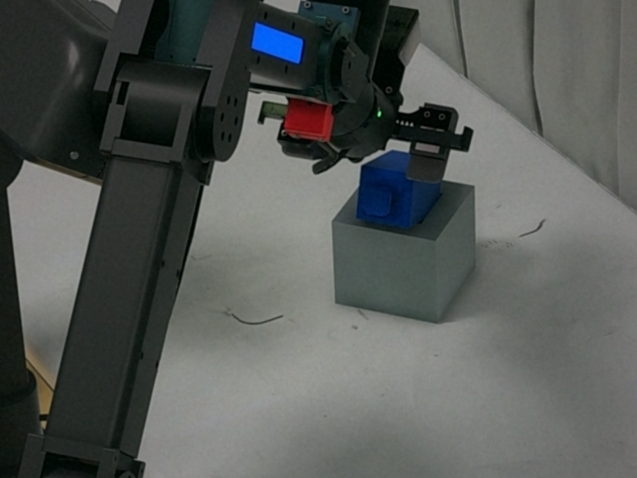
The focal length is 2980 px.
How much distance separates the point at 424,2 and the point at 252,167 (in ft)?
0.904

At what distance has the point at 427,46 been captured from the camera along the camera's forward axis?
2.836 m

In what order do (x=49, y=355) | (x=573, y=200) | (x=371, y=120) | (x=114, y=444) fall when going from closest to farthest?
(x=114, y=444), (x=371, y=120), (x=49, y=355), (x=573, y=200)

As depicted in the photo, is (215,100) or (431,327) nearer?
(215,100)

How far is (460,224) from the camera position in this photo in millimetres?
2443

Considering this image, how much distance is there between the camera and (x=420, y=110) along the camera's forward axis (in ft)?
7.572

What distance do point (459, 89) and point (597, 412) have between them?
525 mm

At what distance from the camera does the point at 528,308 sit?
2448 mm

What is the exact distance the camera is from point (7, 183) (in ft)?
6.556

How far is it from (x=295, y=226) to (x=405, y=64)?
0.947ft

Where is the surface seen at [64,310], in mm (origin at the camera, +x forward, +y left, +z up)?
(2473, 211, -59)

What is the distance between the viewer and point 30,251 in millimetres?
2553

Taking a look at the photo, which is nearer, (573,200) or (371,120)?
(371,120)

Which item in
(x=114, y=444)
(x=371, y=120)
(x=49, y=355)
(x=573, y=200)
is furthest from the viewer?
(x=573, y=200)

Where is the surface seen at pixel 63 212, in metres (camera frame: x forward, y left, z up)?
(2.605, 0.222, 0.023)

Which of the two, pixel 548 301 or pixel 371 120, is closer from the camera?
pixel 371 120

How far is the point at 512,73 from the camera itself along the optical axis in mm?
2702

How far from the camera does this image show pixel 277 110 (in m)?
2.335

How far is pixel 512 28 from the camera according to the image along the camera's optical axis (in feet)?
8.790

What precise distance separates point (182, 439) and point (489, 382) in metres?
0.248

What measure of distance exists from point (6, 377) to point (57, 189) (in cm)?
56.5

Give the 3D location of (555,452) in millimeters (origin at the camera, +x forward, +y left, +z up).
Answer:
(2279, -181, -163)

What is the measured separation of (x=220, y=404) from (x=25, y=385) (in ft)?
0.922
